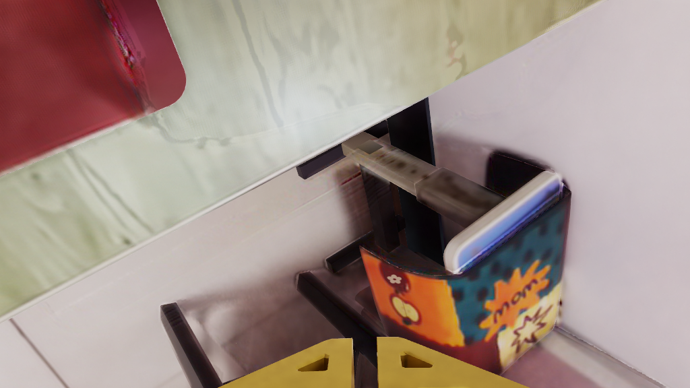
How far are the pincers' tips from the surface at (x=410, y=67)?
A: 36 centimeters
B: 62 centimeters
A: 36 centimeters

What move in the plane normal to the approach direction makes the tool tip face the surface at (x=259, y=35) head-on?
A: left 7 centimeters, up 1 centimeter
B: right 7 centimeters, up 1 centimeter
A: left 7 centimeters, up 1 centimeter

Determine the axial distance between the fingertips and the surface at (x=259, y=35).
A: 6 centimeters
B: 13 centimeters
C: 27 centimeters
C: 27 centimeters

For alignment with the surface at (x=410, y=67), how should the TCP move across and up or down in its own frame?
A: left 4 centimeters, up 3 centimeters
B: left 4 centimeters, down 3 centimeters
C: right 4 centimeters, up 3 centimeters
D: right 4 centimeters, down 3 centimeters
D: right 4 centimeters, down 3 centimeters

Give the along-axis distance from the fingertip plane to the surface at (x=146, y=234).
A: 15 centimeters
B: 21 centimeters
B: 21 centimeters

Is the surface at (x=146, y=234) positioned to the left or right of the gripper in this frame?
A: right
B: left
B: left

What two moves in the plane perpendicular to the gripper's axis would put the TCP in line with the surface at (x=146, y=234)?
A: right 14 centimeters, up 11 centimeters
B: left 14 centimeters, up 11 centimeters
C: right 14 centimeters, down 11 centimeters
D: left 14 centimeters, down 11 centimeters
D: left 14 centimeters, down 11 centimeters

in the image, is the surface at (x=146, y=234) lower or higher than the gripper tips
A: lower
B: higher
B: higher

